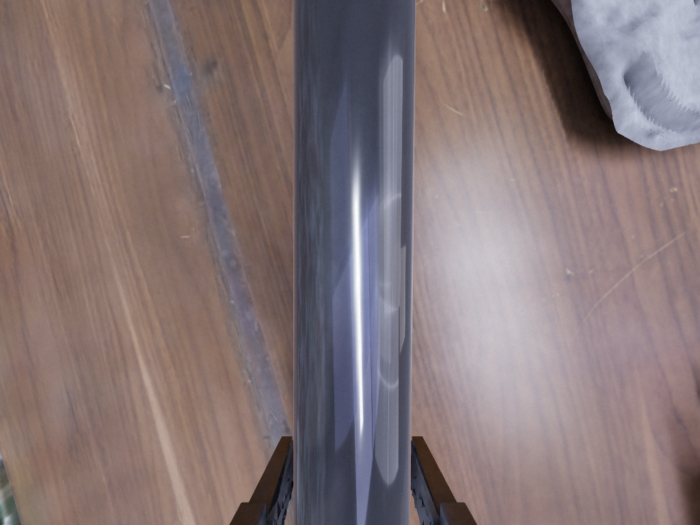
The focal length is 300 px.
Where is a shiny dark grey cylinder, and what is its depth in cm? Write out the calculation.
Location: (355, 383)
Edges: (293, 262), (412, 262)
Size in the image = 412 - 293 = 119 px
True size: about 4.0 cm
Distance = focal length * true size / size in the image = 300 * 4.0 / 119 = 10.1 cm
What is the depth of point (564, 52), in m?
0.18
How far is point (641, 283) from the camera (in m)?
0.19
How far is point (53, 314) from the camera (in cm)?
26.0
